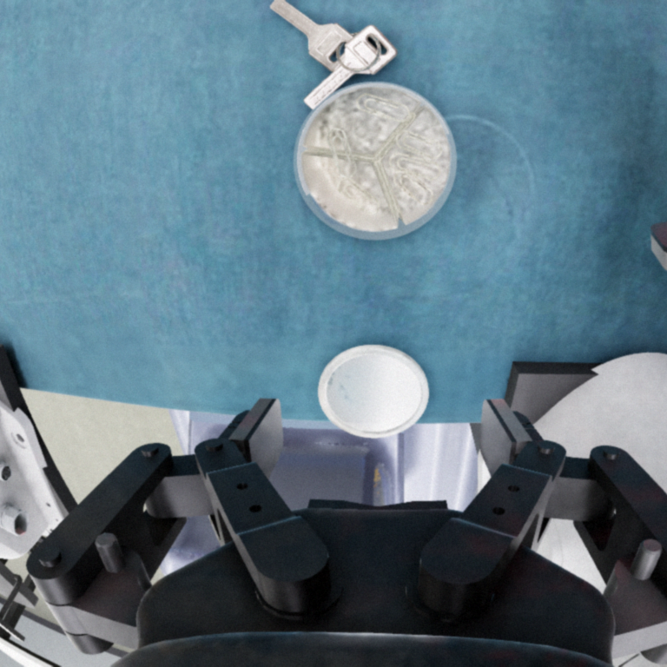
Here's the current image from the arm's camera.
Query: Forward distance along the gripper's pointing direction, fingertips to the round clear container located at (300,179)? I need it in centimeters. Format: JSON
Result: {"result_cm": 1.2}
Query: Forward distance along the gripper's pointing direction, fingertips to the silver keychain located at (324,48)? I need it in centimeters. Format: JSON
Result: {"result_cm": 2.2}
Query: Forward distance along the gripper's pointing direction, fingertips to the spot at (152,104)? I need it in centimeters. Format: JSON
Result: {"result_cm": 2.9}
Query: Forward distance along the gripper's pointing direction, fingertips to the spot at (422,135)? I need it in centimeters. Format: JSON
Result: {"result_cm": 1.5}
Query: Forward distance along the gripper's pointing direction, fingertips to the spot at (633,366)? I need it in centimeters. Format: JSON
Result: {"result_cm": 4.6}
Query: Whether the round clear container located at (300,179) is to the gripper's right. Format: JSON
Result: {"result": false}
